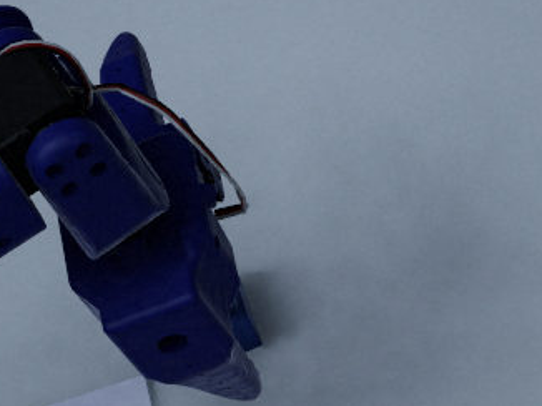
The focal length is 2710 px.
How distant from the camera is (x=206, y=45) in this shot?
1040 millimetres

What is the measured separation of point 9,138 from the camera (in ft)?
2.51

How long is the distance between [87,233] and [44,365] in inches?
7.67

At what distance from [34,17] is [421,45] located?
16.2 centimetres

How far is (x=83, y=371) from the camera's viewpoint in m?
0.97

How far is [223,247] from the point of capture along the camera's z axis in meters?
0.83

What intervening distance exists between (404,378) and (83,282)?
0.487 feet

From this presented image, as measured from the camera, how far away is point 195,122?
102.0cm

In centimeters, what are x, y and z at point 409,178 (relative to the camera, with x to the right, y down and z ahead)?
(5.0, -0.9, 97.9)

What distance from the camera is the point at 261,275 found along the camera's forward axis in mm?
972

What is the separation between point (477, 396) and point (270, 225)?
0.366 ft

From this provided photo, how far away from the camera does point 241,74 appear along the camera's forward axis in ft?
3.37

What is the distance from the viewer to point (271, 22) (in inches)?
40.86

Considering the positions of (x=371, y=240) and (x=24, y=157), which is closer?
(x=24, y=157)

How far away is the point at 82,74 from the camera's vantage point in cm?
78.6

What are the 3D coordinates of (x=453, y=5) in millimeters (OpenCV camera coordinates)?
(68, -74, 1019)

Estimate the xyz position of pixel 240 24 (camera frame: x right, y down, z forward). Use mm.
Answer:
(-12, -69, 1042)

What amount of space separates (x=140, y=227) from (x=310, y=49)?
0.24m

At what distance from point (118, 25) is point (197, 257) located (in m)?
0.25

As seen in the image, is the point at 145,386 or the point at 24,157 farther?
the point at 145,386
